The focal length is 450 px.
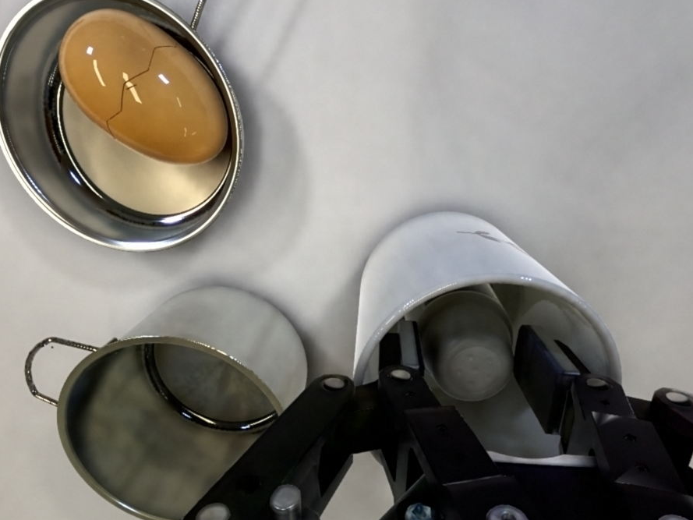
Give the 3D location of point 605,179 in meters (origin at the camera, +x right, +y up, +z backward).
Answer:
(0.119, 0.036, -0.206)

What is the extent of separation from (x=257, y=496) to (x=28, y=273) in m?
0.218

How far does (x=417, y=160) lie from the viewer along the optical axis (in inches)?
8.20

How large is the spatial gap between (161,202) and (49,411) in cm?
14.9

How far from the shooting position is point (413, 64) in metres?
0.198

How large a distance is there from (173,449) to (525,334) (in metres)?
0.186

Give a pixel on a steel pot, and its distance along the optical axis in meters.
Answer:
(187,359), 0.243 meters

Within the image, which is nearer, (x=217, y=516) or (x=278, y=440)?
(x=217, y=516)

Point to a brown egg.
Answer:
(176, 99)

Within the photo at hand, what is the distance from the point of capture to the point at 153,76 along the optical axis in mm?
164

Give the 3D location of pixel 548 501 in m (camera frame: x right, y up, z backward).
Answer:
(0.038, -0.045, -0.078)

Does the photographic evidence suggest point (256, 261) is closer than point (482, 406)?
No

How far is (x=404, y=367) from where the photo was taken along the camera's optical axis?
0.403 feet

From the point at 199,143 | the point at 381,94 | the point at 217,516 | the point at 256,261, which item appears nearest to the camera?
the point at 217,516

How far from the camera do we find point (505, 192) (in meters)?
0.210

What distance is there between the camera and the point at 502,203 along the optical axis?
21.1 centimetres

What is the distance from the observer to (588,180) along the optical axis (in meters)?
0.206

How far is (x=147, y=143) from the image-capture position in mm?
174

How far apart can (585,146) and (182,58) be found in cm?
17.0
